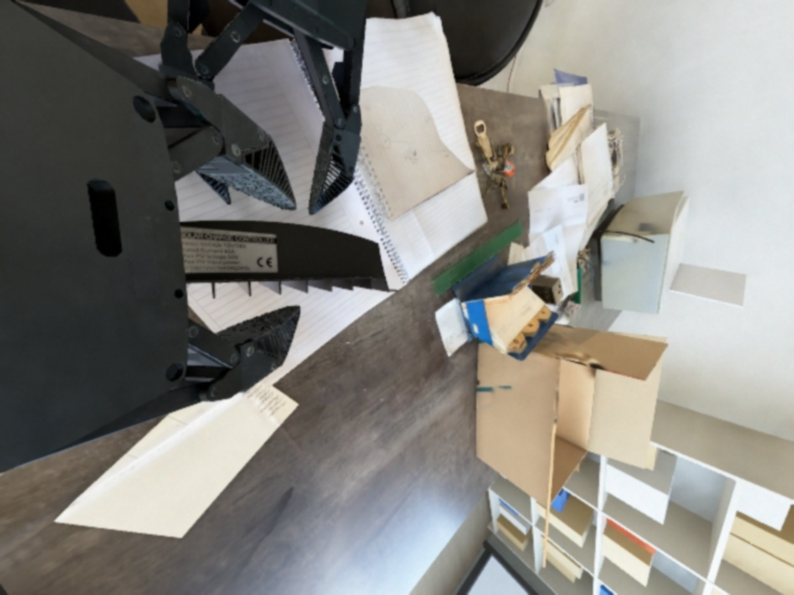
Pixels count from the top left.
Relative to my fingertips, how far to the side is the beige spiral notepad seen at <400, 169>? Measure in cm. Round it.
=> right: 7 cm
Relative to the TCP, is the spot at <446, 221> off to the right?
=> yep
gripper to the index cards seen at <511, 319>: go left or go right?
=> right
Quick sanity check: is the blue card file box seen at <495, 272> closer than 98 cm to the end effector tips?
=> yep
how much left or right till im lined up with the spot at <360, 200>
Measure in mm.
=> right: 25 mm
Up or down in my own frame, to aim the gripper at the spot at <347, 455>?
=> down
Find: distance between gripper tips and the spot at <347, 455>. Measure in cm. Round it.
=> 31 cm
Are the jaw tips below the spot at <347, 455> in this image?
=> nope
